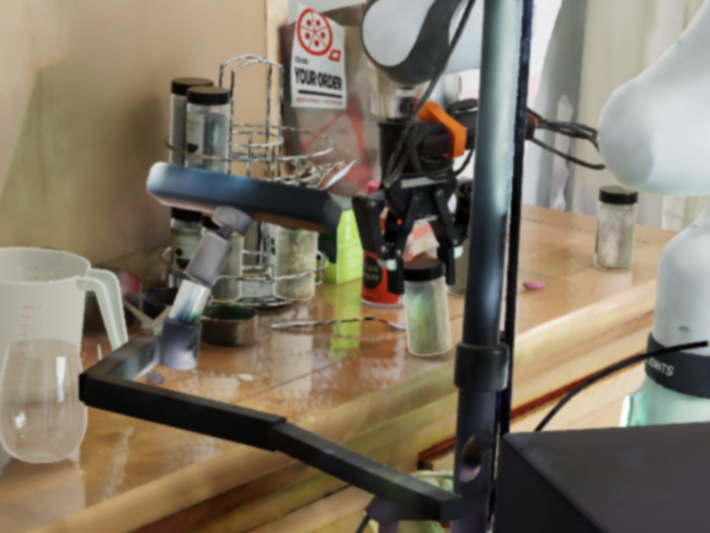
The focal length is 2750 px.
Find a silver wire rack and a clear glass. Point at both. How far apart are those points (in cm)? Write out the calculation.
Silver wire rack: at (234, 156), depth ~ 296.1 cm
Clear glass: at (37, 416), depth ~ 234.3 cm
Gap in the image plane ~ 29.1 cm
Depth gap = 296.1 - 234.3 = 61.8 cm
Total distance = sqrt(gap in the image plane**2 + depth gap**2) = sqrt(29.1**2 + 61.8**2) = 68.3 cm
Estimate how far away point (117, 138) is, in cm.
288.4
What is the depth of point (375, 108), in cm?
268.1
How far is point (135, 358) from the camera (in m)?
2.310
